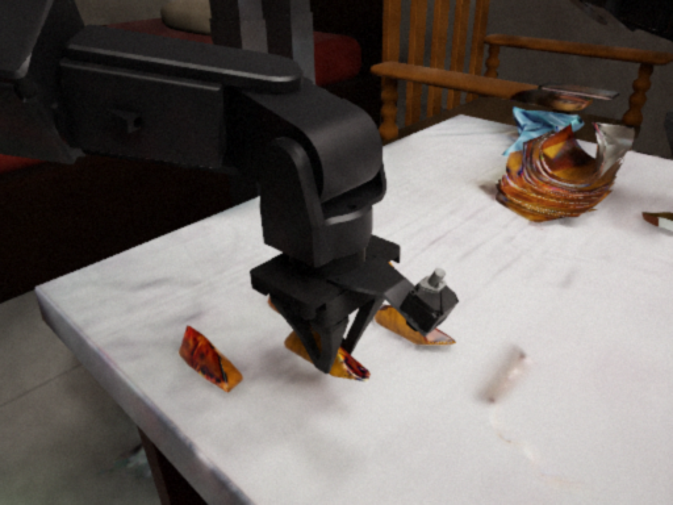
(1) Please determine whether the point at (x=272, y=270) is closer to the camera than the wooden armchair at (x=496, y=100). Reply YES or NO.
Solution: YES.
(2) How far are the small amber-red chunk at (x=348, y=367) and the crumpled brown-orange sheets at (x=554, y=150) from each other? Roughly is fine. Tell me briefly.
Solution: About 55 centimeters.
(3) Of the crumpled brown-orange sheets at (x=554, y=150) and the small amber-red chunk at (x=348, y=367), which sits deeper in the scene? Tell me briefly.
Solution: Looks like the crumpled brown-orange sheets.
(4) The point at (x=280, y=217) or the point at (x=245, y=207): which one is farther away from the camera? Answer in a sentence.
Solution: I'd go with the point at (x=245, y=207).
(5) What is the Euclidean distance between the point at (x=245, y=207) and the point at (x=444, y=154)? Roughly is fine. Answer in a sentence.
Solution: It comes to 39 centimeters.
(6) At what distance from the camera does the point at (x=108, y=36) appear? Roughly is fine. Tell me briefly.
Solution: Estimated at 35 centimeters.
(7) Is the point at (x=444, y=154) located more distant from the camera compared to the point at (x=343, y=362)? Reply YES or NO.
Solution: YES.
